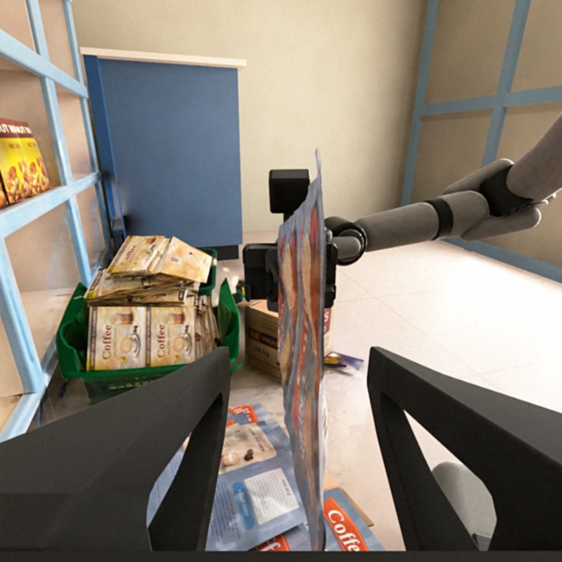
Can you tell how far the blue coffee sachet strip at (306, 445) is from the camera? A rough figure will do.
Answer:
It's roughly 14 centimeters from the lens.
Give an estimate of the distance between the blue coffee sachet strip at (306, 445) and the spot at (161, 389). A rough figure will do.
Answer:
Around 9 centimeters, point to point.
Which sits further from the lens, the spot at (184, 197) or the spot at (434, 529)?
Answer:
The spot at (184, 197) is further.
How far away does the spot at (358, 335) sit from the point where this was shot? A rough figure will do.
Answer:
That's 132 centimeters.
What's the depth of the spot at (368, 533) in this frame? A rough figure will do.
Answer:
The camera is 39 centimeters from the spot at (368, 533).
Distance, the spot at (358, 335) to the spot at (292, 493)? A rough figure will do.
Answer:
roughly 104 centimeters
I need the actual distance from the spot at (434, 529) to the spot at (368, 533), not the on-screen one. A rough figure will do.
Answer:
I'd say 39 centimeters.
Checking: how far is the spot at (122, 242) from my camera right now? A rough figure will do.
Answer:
184 centimeters, roughly.
